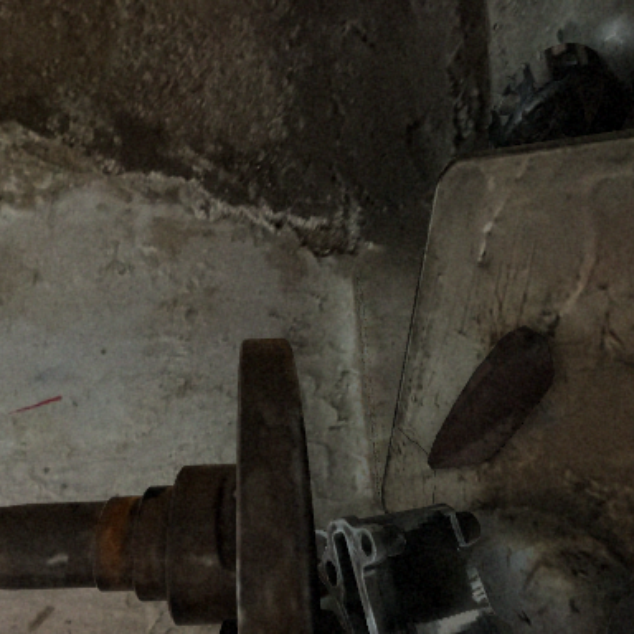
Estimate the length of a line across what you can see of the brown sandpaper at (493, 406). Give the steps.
Real size ≈ 3.4 cm
Edge pixels: (465, 385), (521, 427)
Size in the image = √((521 − 465)² + (427 − 385)²) = 70 px
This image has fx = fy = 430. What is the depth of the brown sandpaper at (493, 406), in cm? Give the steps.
Depth = focal length × real size / size in the image = 430 × 3.4 / 70 = 20.9 cm
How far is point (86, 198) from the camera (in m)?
0.35
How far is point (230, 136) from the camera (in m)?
0.41
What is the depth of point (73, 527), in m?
0.10
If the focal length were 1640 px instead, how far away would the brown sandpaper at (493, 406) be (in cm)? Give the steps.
Depth = focal length × real size / size in the image = 1640 × 3.4 / 70 = 79.7 cm
